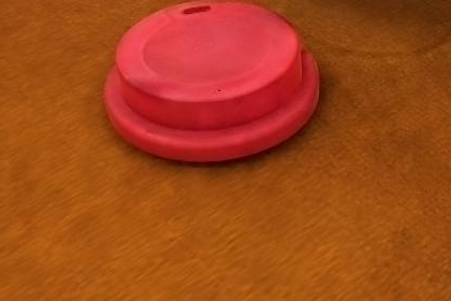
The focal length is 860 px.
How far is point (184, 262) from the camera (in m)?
0.33
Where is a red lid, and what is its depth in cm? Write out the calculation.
Location: (204, 48)
Endpoints: (106, 81), (318, 81)
Size in pixels = 318 - 106 = 212 px
Actual size ~ 9.5 cm
Distance from the camera = focal length * actual size / size in pixels = 860 * 9.5 / 212 = 38.5 cm
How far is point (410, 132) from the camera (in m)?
0.38
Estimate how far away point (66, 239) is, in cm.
33.5
